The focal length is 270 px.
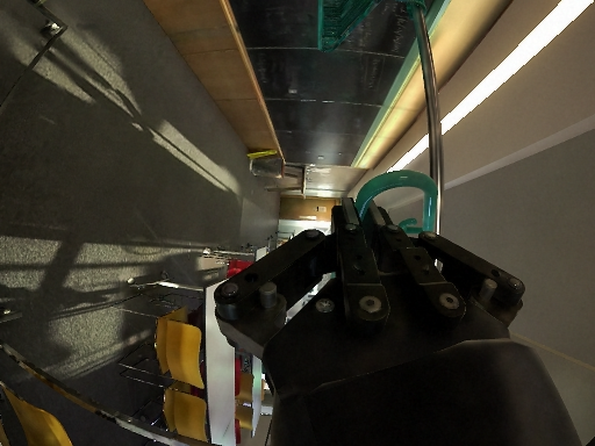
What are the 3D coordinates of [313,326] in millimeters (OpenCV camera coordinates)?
(5, 31, 76)

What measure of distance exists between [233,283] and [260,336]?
20 millimetres

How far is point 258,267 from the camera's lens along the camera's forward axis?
9.9cm

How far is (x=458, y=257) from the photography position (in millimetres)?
103

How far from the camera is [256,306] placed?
0.090m

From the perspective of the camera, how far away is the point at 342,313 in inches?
3.15

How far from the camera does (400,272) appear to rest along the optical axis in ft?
0.323

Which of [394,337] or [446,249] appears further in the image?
[446,249]

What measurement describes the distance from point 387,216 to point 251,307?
95 mm

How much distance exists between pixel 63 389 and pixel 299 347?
2.622ft

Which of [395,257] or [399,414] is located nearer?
[399,414]

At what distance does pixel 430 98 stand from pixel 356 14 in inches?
11.78

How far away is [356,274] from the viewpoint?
8.7 cm

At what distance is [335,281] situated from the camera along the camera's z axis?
0.095m

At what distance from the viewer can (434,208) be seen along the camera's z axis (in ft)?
0.472

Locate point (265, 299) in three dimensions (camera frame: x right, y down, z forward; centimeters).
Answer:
(-1.1, 2.6, 8.8)

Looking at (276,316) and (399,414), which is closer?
(399,414)
